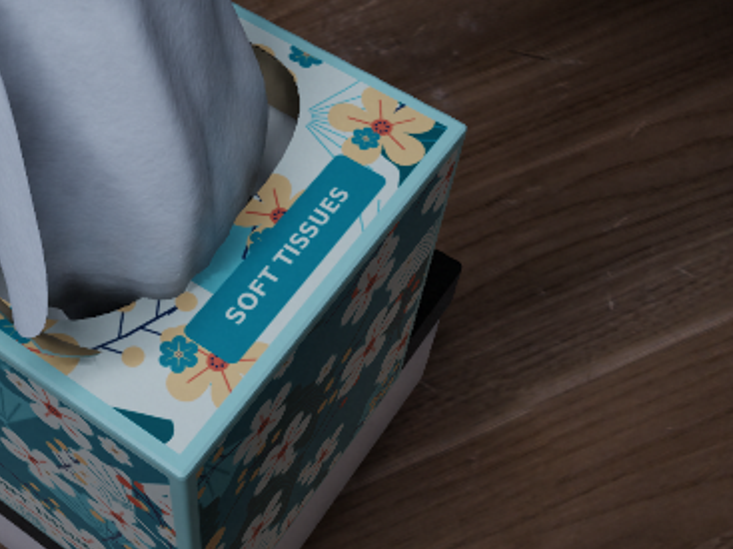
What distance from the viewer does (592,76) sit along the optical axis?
22.63 inches

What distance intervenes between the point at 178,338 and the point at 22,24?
0.073 meters

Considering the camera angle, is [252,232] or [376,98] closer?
[252,232]

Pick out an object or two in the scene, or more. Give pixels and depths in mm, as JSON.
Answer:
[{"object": "tissue", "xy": [104, 172], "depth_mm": 202}]

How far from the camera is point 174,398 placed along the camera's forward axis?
21.9 cm

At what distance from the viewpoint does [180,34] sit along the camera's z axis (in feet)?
0.669

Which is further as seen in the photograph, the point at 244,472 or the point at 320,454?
the point at 320,454

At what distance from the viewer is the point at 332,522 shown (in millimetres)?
431

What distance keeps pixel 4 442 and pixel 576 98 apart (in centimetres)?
37.5

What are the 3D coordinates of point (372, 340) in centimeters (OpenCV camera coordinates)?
(0.2, 1.8, 29.9)

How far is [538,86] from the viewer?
1.862 feet

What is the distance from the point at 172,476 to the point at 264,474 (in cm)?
6.0

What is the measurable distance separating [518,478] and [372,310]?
19.5 centimetres

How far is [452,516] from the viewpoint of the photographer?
0.438m

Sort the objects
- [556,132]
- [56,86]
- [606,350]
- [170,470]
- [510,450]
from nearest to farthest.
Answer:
[56,86] → [170,470] → [510,450] → [606,350] → [556,132]

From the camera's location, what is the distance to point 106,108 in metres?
0.192

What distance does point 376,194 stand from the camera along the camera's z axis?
25.1 centimetres

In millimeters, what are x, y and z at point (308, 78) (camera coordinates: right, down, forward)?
(-14, -48, 268)
